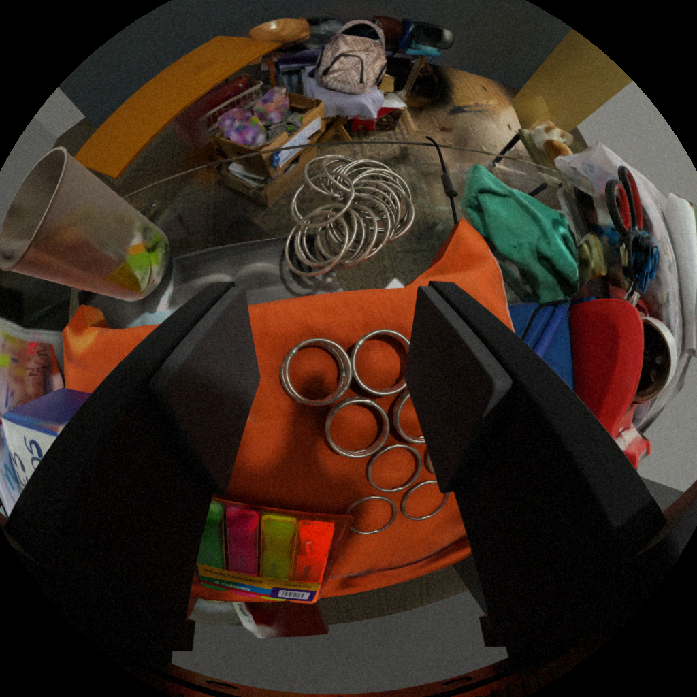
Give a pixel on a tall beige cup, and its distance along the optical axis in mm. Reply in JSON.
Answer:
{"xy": [128, 261], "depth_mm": 134}

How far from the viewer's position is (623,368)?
16.0 centimetres

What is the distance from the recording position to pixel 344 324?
150 mm

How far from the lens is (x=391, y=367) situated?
153mm

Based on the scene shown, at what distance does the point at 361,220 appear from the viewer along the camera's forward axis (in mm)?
181

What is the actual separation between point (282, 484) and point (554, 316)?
279mm

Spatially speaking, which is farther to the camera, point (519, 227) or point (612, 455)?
point (519, 227)

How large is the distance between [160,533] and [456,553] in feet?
0.953

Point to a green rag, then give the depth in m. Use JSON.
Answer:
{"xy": [544, 252], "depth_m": 0.189}

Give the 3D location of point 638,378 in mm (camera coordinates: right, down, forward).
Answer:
(270, 28, 145)

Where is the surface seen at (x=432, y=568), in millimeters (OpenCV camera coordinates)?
(86, 224, 201)

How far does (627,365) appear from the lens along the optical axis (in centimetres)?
15.6

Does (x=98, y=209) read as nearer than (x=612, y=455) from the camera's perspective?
No

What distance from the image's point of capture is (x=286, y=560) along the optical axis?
0.142m

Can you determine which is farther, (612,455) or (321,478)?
(321,478)

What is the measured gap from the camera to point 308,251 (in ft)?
0.643

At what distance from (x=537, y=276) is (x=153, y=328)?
1.025 ft

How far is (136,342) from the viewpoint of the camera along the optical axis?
0.138 metres

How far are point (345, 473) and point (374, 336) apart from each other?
0.276 feet
